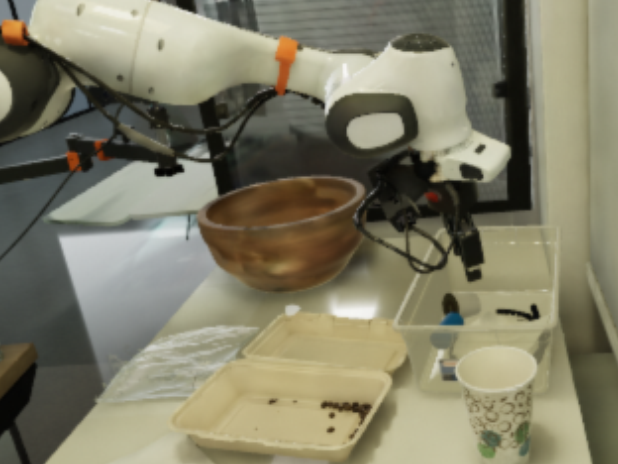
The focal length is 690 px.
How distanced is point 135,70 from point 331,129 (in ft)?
0.722

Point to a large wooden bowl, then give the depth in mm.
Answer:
(300, 246), 1180 mm

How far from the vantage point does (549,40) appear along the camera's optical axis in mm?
1049

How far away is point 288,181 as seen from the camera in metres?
1.431

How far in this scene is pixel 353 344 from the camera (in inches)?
41.10

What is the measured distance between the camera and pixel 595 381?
44.89 inches

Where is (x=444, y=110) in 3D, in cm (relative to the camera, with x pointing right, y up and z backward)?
(16.6, 14.8, -83.0)

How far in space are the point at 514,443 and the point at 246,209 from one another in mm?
826

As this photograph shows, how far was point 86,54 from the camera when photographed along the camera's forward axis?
0.807m

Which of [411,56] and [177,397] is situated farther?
[177,397]

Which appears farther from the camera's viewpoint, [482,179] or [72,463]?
[72,463]

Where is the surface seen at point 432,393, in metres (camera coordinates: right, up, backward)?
(0.163, -0.212, -0.894)

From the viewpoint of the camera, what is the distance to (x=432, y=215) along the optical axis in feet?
4.770

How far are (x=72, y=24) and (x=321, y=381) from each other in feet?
1.642

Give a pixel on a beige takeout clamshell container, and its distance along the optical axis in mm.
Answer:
(306, 355), 1020 mm

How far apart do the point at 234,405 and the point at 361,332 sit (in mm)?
212

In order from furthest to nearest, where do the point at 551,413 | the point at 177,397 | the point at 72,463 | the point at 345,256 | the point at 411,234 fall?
the point at 411,234 > the point at 345,256 > the point at 177,397 > the point at 72,463 > the point at 551,413

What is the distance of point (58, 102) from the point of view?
851mm

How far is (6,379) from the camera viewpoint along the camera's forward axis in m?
1.177

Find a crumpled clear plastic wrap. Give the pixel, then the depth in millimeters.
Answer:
(193, 357), 1046 millimeters

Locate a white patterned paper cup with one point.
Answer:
(492, 411)
